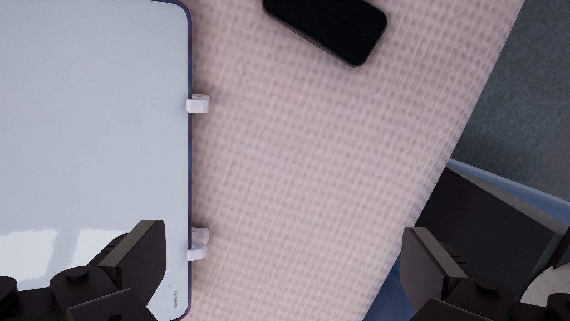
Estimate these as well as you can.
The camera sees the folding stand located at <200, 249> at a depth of 37 centimeters.
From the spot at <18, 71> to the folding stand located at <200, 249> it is 20 centimeters.
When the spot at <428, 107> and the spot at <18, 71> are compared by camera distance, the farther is the spot at <428, 107>.
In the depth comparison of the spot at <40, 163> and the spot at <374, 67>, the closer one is the spot at <40, 163>.
